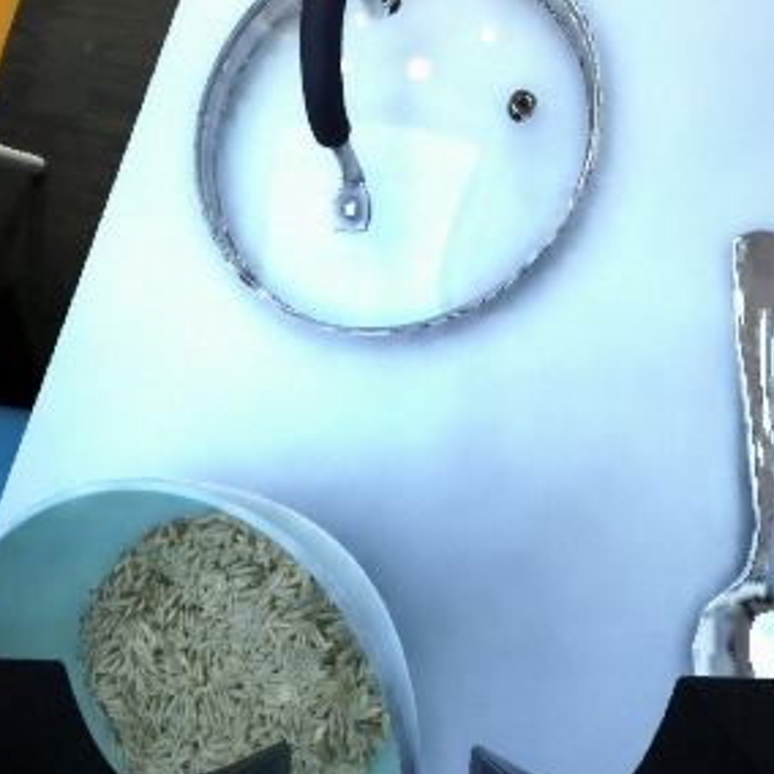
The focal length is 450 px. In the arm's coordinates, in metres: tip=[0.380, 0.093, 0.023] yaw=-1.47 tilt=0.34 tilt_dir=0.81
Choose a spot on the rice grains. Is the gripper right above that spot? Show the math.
Rice grains: pixel (233, 682)
Where the gripper would land: (392, 723)
Gap right in the picture ≈ -0.060 m
Gap up in the picture ≈ 0.001 m
Picture right, in the arm's axes = (cos(yaw), sin(yaw)) = (cos(-1.47), sin(-1.47)) = (0.101, -0.995)
Picture up, in the arm's axes = (-sin(yaw), cos(yaw)) = (0.995, 0.101)
Move = gap right × picture right + gap up × picture up = -0.060 × (0.101, -0.995) + 0.001 × (0.995, 0.101) = (-0.005, 0.060) m
New position = tip + move = (0.380, 0.093) + (-0.005, 0.060) = (0.375, 0.153) m
Length of the move = √((-0.005)² + 0.060²) = 0.060 m
Lined up (within 0.02 m)? 0.060 ≥ 0.02, so no
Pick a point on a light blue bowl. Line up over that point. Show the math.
Light blue bowl: pixel (80, 530)
Where the gripper would land: (392, 723)
Gap right in the picture ≈ -0.103 m
Gap up in the picture ≈ 0.058 m
Picture right, in the arm's axes = (cos(yaw), sin(yaw)) = (cos(-1.47), sin(-1.47)) = (0.101, -0.995)
Picture up, in the arm's axes = (-sin(yaw), cos(yaw)) = (0.995, 0.101)
Move = gap right × picture right + gap up × picture up = -0.103 × (0.101, -0.995) + 0.058 × (0.995, 0.101) = (0.047, 0.108) m
New position = tip + move = (0.380, 0.093) + (0.047, 0.108) = (0.427, 0.201) m
Length of the move = √(0.047² + 0.108²) = 0.118 m
Already lined up (within 0.02 m)? 0.118 ≥ 0.02, so no
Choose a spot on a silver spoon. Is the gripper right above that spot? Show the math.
Silver spoon: pixel (720, 644)
Where the gripper would land: (392, 723)
Gap right in the picture ≈ 0.106 m
Gap up in the picture ≈ 0.024 m
Picture right, in the arm's axes = (cos(yaw), sin(yaw)) = (cos(-1.47), sin(-1.47)) = (0.101, -0.995)
Picture up, in the arm's axes = (-sin(yaw), cos(yaw)) = (0.995, 0.101)
Move = gap right × picture right + gap up × picture up = 0.106 × (0.101, -0.995) + 0.024 × (0.995, 0.101) = (0.035, -0.103) m
New position = tip + move = (0.380, 0.093) + (0.035, -0.103) = (0.415, -0.010) m
Length of the move = √(0.035² + (-0.103)²) = 0.109 m
Lined up (within 0.02 m)? 0.109 ≥ 0.02, so no
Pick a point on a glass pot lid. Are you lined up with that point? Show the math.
Glass pot lid: pixel (440, 148)
Where the gripper would land: (392, 723)
Gap right in the picture ≈ 0.008 m
Gap up in the picture ≈ 0.193 m
Picture right, in the arm's axes = (cos(yaw), sin(yaw)) = (cos(-1.47), sin(-1.47)) = (0.101, -0.995)
Picture up, in the arm's axes = (-sin(yaw), cos(yaw)) = (0.995, 0.101)
Move = gap right × picture right + gap up × picture up = 0.008 × (0.101, -0.995) + 0.193 × (0.995, 0.101) = (0.193, 0.012) m
New position = tip + move = (0.380, 0.093) + (0.193, 0.012) = (0.573, 0.105) m
Length of the move = √(0.193² + 0.012²) = 0.193 m
Lined up (within 0.02 m)? 0.193 ≥ 0.02, so no
